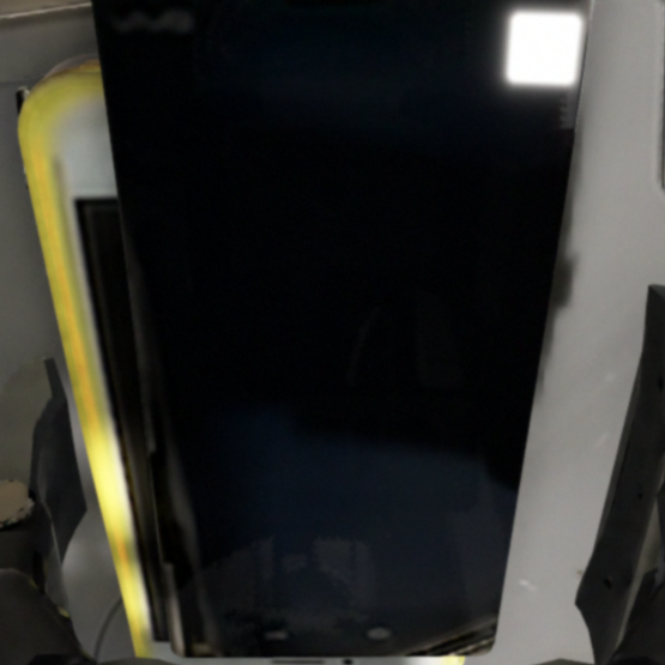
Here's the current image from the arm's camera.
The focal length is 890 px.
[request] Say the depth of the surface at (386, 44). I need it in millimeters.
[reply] Maybe 122 millimeters.
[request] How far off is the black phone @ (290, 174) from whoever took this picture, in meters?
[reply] 0.131 meters or so.
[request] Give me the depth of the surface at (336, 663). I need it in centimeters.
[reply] It's 19.9 centimeters away.
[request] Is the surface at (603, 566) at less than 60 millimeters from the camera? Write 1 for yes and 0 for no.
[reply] 0
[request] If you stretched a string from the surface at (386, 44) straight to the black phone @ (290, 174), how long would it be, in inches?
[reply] About 0.9 inches apart.
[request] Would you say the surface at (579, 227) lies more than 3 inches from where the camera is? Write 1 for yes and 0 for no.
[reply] 1
